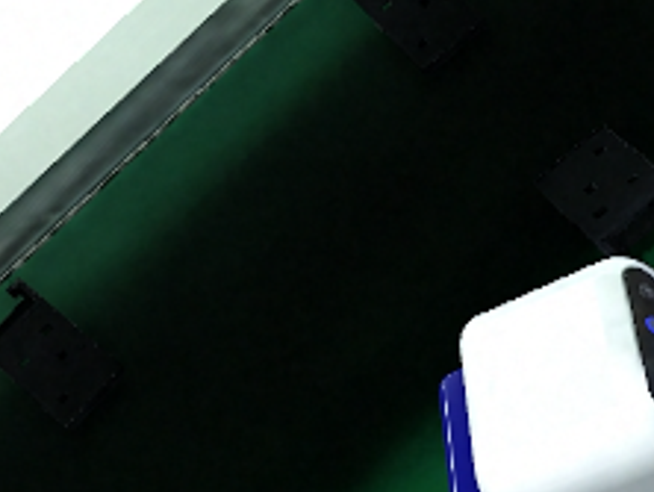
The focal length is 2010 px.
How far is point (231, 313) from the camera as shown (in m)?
1.822

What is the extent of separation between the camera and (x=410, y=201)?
177.6 centimetres

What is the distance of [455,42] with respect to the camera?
187.4 centimetres

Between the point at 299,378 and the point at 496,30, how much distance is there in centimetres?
39.6

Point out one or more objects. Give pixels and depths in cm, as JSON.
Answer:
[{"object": "black housing", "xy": [413, 25], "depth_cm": 191.6}]

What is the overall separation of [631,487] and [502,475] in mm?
74

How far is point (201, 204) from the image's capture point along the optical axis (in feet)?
6.454

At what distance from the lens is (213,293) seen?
1858 millimetres

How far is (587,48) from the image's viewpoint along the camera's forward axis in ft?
5.819

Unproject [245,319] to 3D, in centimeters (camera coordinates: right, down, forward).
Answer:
(-7.2, 6.6, 180.3)

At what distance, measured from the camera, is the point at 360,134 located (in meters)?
1.889

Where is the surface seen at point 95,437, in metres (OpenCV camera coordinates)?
(-0.208, 0.172, 1.818)

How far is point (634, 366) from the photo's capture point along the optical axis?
3.857 ft

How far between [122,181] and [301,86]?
224 millimetres
